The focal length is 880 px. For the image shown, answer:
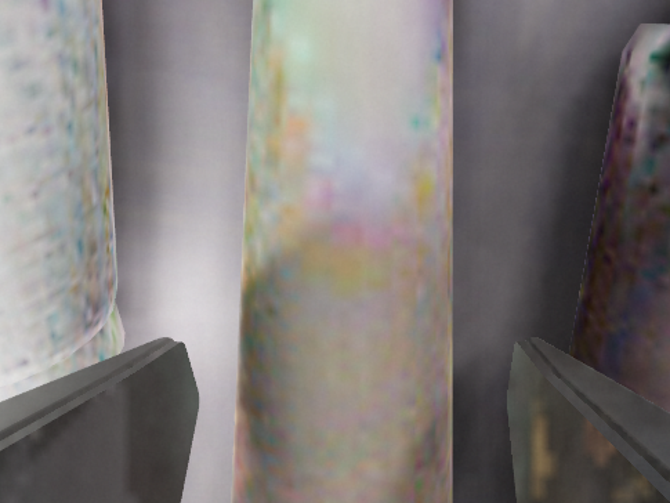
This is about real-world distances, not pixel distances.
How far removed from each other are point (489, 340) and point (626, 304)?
3.0 cm

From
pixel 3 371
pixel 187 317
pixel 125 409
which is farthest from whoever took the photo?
pixel 187 317

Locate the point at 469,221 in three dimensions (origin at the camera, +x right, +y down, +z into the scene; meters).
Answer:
(0.017, -0.004, 0.111)

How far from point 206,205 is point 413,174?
3.8cm

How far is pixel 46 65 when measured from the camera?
9.2 centimetres

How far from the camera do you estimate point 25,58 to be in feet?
0.295

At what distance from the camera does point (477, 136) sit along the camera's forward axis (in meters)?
0.108

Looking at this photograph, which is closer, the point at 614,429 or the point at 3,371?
the point at 614,429

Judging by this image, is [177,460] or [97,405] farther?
[177,460]

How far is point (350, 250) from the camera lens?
90 mm

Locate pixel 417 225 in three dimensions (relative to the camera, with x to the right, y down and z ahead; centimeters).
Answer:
(0.9, -0.3, 9.2)

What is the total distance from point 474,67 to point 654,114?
28 mm

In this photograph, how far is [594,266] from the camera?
0.302 feet

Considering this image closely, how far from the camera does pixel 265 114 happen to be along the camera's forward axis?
92 millimetres

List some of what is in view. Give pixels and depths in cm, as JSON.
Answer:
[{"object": "thread cone", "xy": [333, 28], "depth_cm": 8.6}]

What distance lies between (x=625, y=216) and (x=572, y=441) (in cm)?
3.0

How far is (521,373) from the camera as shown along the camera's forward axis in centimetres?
9.0

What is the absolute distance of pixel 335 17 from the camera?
8.6cm
